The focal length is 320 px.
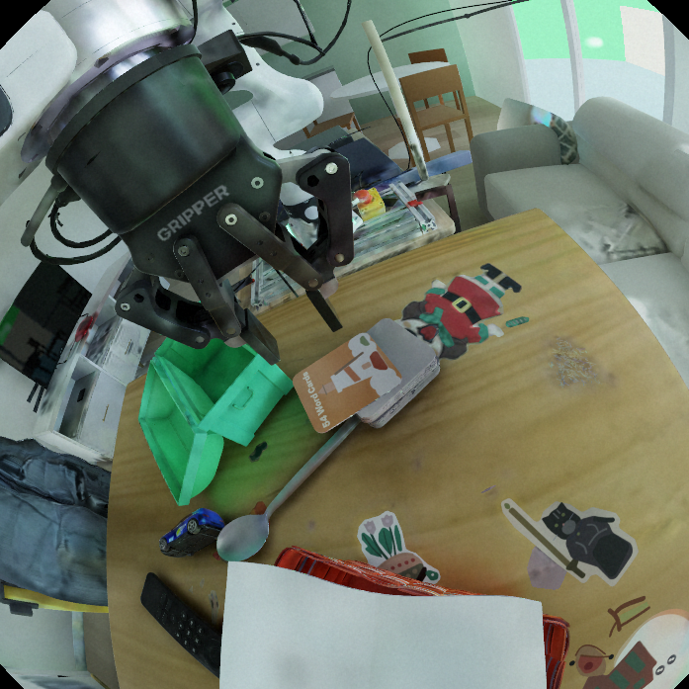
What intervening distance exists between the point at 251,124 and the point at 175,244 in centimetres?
52.8

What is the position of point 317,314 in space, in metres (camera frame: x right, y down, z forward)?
(-0.027, -0.030, 0.323)

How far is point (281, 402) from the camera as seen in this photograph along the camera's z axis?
0.279 m

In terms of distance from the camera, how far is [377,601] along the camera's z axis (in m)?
0.092

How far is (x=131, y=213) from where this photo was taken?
0.300 feet

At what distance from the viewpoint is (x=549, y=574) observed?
0.129 meters

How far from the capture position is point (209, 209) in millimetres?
123

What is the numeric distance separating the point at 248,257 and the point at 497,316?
0.652 ft

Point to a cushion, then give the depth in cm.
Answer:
[567,146], 111.1 cm

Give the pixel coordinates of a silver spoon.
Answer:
(246, 543)

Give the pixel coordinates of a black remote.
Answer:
(198, 646)

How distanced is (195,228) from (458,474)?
0.681 feet

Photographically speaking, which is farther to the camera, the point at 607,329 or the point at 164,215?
the point at 607,329

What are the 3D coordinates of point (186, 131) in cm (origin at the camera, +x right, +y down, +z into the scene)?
(-5.4, -7.3, 8.3)

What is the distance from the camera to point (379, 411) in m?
0.211

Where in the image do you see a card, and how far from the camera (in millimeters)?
(318, 392), 231 millimeters

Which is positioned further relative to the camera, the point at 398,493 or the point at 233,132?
the point at 398,493

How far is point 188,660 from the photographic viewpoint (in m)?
0.158

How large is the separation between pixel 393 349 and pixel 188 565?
26.4 centimetres

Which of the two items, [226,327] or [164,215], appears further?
[226,327]

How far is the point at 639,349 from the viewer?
175 mm
